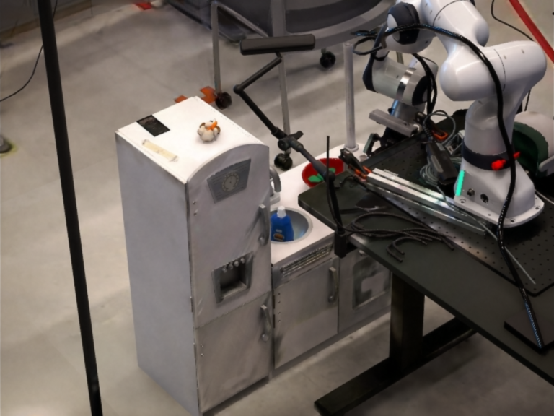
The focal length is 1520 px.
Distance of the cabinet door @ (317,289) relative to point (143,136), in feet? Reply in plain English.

Around 2.3 ft, point to point.

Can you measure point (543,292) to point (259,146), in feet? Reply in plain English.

About 2.6 ft.

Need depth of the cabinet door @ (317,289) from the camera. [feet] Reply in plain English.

Roughly 13.8 ft.

